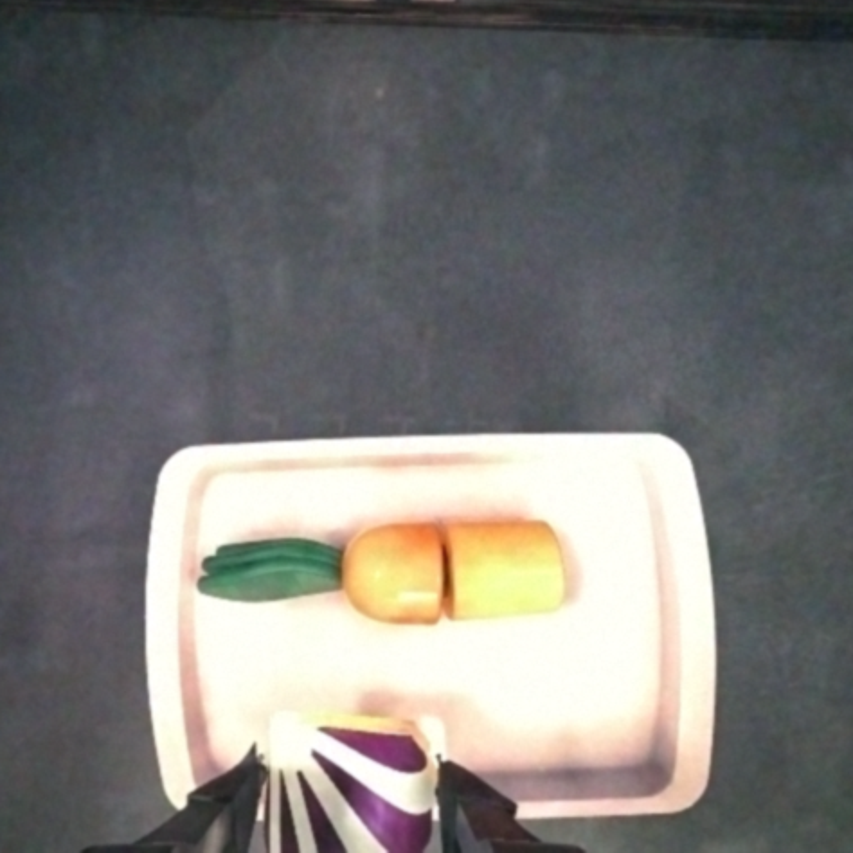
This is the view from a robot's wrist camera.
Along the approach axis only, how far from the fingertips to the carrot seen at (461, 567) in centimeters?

1.2

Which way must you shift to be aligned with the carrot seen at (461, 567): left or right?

right

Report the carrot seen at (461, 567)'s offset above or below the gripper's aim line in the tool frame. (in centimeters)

up: 6.3

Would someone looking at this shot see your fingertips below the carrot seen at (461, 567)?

yes

